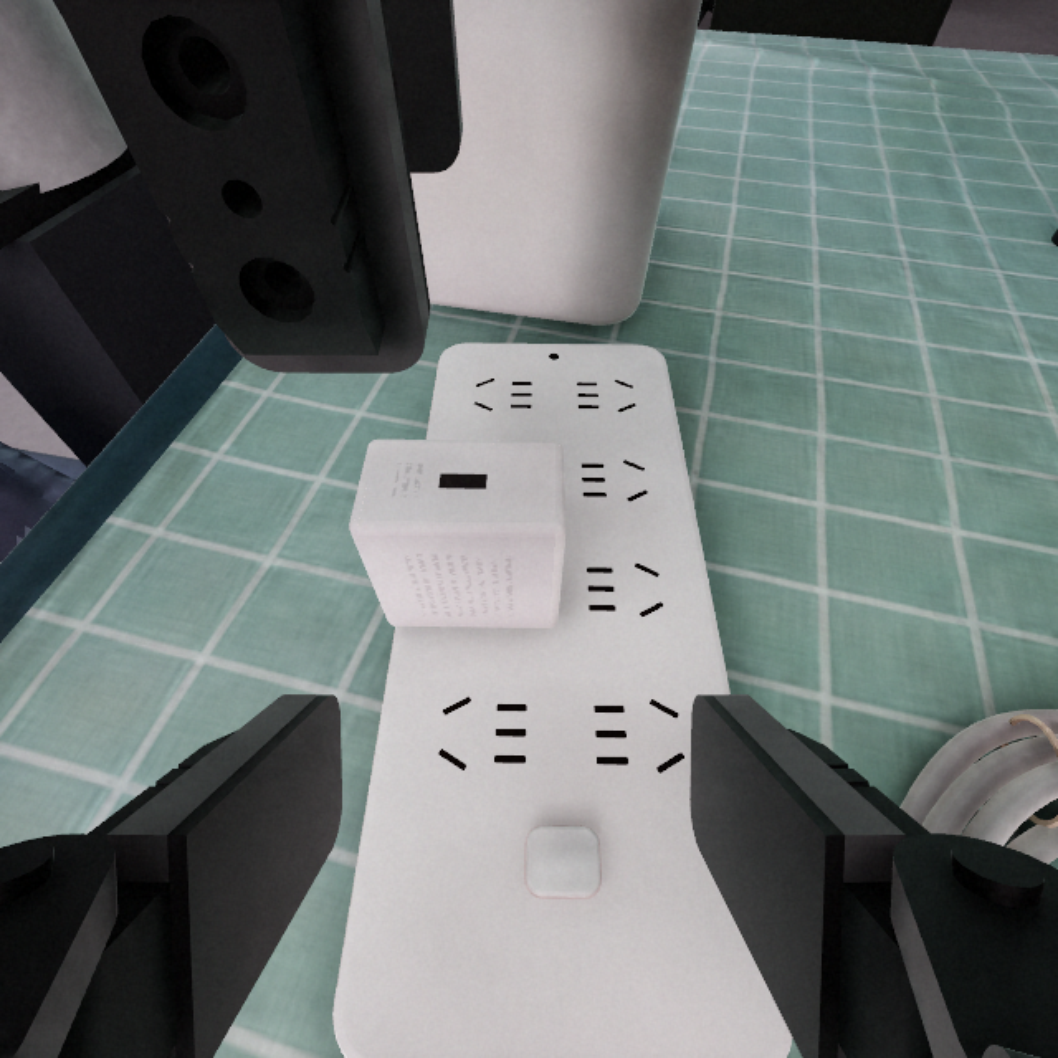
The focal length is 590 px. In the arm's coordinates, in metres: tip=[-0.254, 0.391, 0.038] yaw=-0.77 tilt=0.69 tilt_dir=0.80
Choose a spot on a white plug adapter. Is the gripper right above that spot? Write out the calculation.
White plug adapter: at (508, 546)
Going straight down, the gripper lands at: (520, 841)
Error right in the picture: about -0.002 m
Error up in the picture: about 0.052 m
Picture right, in the arm's axes = (cos(yaw), sin(yaw)) = (cos(-0.77), sin(-0.77)) = (0.718, -0.696)
Picture up, in the arm's axes = (-sin(yaw), cos(yaw)) = (0.696, 0.718)
Move = error right * picture right + error up * picture up = -0.002 * (0.718, -0.696) + 0.052 * (0.696, 0.718) = (0.035, 0.039) m
Target = tip + move = (-0.254, 0.391) + (0.035, 0.039) = (-0.219, 0.430) m
Length of the move = sqrt(0.035^2 + 0.039^2) = 0.052 m
Lined up (within 0.02 m)? 0.052 >= 0.02, so no
